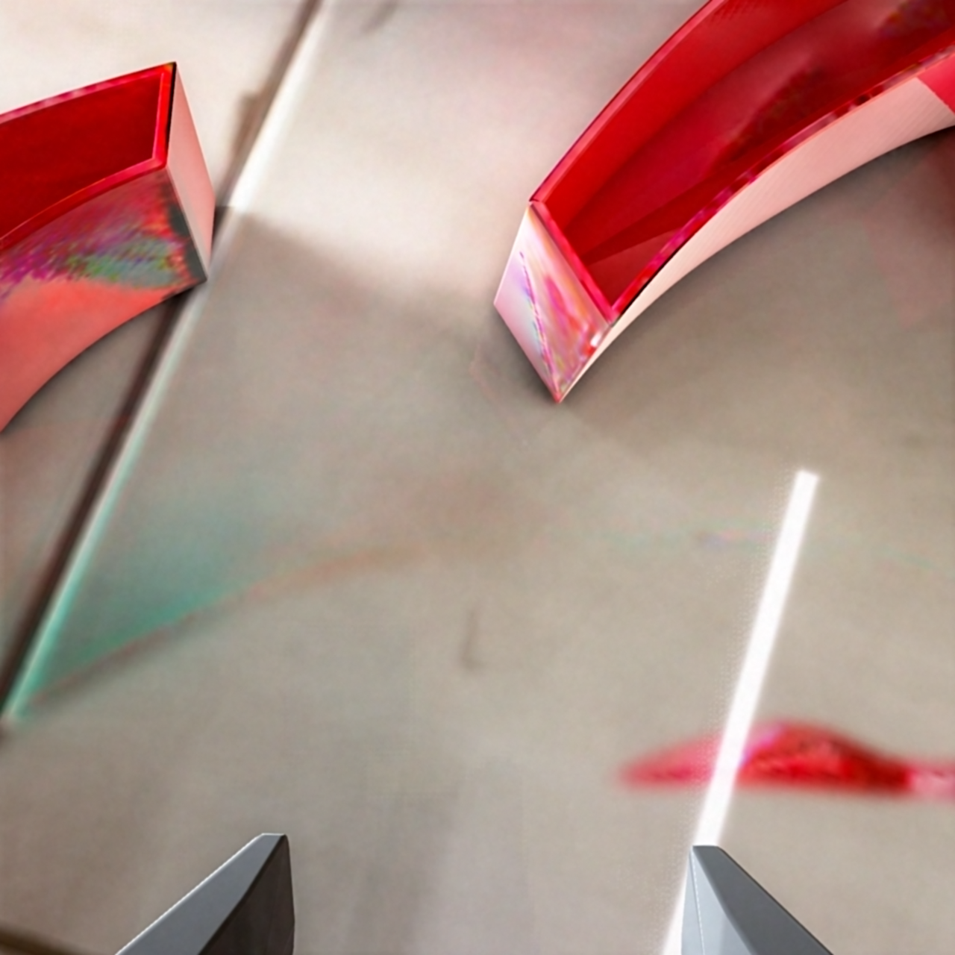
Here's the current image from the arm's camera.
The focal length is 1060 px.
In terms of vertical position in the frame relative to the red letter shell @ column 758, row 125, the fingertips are further down.
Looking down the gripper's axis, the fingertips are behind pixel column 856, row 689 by 74 mm.
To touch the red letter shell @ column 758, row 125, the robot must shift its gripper 49 mm to the right, 71 mm up and 127 mm forward.
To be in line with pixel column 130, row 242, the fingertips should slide 56 mm to the left.
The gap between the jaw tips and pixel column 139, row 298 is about 116 mm.
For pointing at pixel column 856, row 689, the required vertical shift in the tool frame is down.
